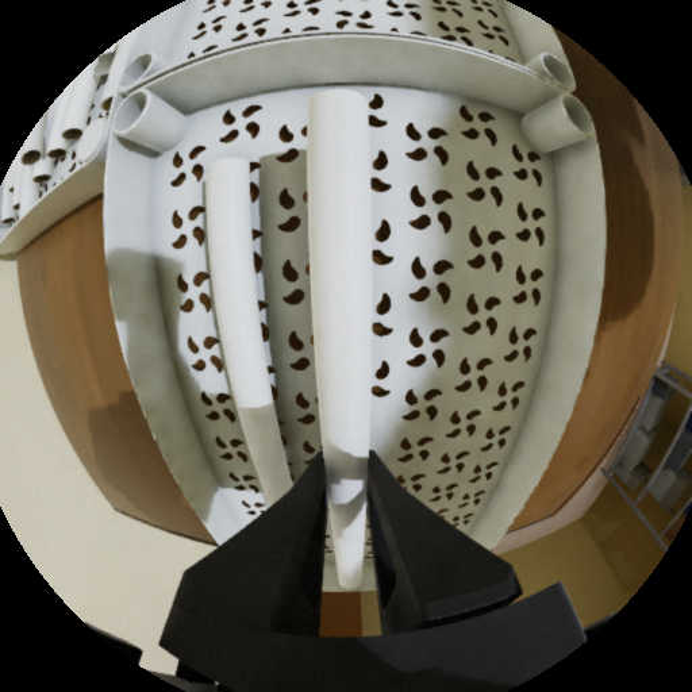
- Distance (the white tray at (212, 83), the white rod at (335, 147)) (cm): 7.5
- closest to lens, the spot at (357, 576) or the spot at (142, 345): spot at (142, 345)
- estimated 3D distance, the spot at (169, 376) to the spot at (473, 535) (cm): 25.5
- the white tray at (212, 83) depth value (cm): 5.6
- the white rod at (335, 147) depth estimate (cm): 5.1
